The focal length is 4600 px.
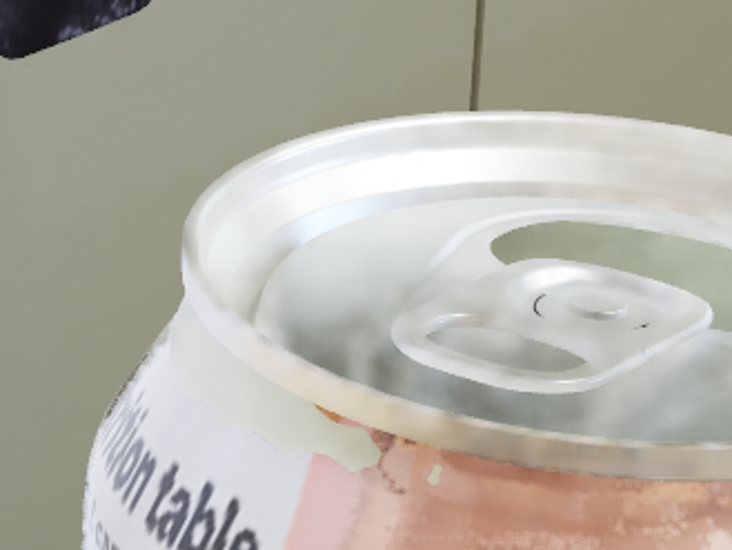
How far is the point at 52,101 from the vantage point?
201.2 cm

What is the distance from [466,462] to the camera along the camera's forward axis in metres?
0.274

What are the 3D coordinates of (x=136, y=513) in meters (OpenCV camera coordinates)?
(-0.014, 0.015, 0.289)

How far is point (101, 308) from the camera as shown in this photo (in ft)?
6.856

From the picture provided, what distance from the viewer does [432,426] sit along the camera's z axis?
0.273 metres

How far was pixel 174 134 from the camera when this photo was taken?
6.913 ft

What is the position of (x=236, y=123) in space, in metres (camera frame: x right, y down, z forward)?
(-0.060, -0.071, 2.152)

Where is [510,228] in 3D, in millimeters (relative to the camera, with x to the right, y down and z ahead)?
(10, -3, 311)

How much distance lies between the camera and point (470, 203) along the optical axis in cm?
31.4

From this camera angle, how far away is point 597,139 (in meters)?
0.320

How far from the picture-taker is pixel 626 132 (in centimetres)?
31.9

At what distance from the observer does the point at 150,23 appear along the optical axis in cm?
206.5
